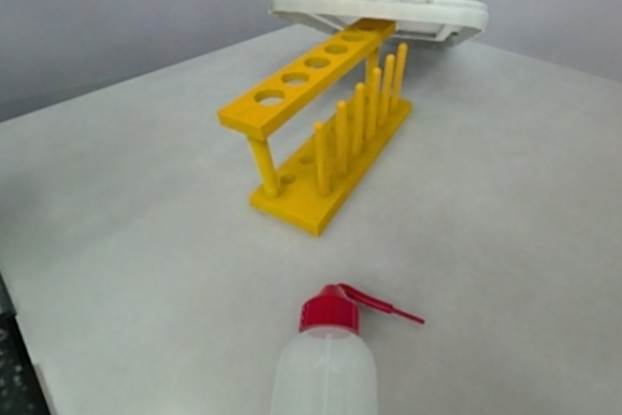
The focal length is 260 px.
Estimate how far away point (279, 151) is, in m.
0.299
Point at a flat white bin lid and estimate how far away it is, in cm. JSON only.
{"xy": [458, 22], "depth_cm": 22.7}
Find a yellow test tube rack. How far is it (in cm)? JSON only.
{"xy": [334, 171], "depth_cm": 25.8}
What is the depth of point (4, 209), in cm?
24.7
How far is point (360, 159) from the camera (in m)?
0.269
